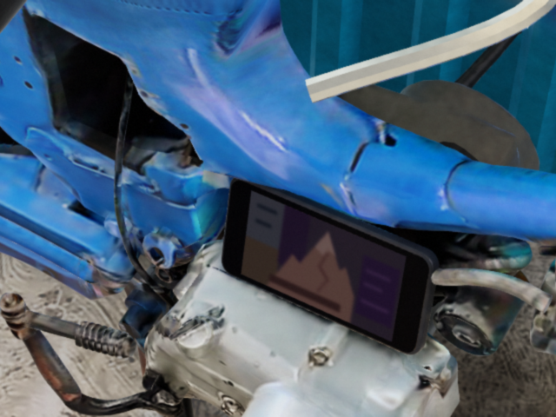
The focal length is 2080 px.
> The point at (416, 210) — depth? Use m.
1.25 m
> Can you measure the point at (181, 243) to the black smartphone at (382, 299)? Use m.
0.17 m
> Work out how far the point at (10, 298) is from the point at (416, 210). Use m.
0.26 m
> From the camera, how far is the black smartphone at (382, 299)? Use m.
1.29 m
